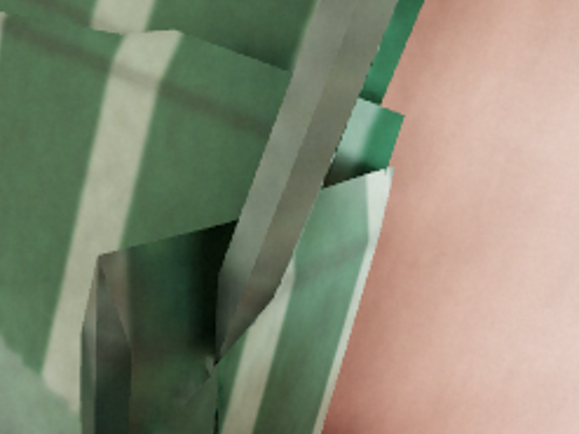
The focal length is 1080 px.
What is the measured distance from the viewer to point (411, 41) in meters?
0.126

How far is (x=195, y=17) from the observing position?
0.121 m

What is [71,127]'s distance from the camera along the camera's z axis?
13.0 cm

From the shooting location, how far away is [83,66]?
0.419 ft

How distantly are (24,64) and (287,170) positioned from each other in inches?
3.04

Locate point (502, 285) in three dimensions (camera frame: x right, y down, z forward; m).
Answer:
(0.025, 0.008, 0.129)

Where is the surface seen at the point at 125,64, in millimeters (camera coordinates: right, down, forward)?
(-19, -18, 125)

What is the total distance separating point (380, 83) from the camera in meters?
0.115

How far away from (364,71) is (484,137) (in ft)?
0.215

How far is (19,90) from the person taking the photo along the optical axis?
0.438 ft

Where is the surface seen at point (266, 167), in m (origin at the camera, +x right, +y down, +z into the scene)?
(-0.001, -0.003, 0.066)

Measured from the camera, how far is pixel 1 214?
138mm

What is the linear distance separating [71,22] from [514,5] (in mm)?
51

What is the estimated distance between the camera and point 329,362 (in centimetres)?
10.7

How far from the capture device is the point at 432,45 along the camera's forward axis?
12.5 cm

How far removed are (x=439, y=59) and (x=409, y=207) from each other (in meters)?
0.018
